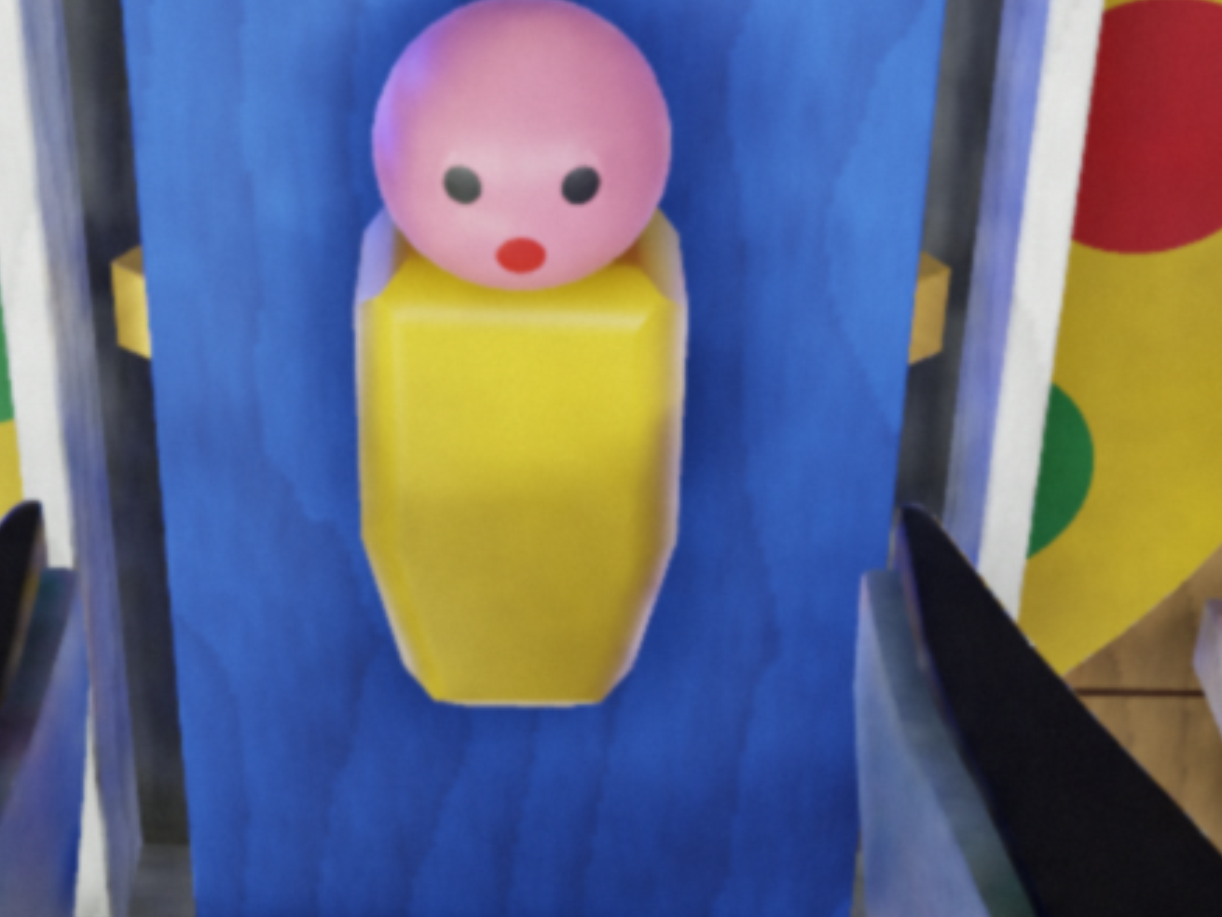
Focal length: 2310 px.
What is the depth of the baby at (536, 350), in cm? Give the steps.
Real size ≈ 1.8 cm
Edges: (355, 350), (685, 350)
Size in the image = 685 - 355 = 330 px
Depth = focal length * real size / size in the image = 2310 * 1.8 / 330 = 12.6 cm
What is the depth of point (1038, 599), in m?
0.185
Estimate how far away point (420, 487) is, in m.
0.127
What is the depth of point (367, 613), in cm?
15.0
